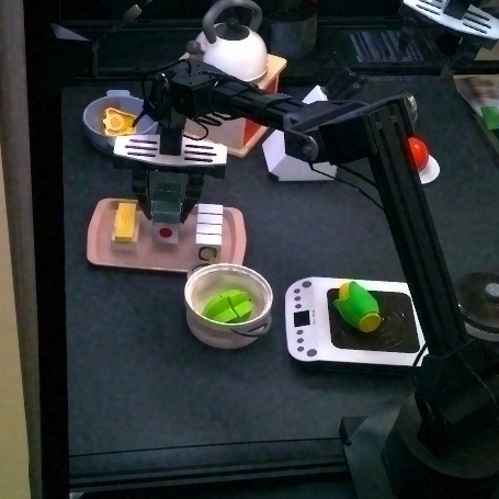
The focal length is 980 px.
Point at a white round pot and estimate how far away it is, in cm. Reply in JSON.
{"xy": [208, 278], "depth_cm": 130.9}
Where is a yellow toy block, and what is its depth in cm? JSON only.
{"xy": [126, 218], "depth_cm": 140.5}
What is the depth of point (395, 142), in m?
0.957
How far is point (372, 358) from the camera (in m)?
1.228
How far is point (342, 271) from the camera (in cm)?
139.6
